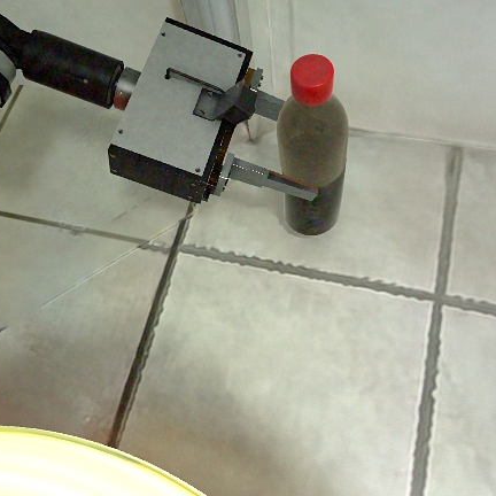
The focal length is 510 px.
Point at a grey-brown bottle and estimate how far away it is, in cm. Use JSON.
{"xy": [310, 140], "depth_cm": 39.9}
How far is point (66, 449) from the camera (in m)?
0.142
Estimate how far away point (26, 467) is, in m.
0.141
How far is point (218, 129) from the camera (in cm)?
43.2
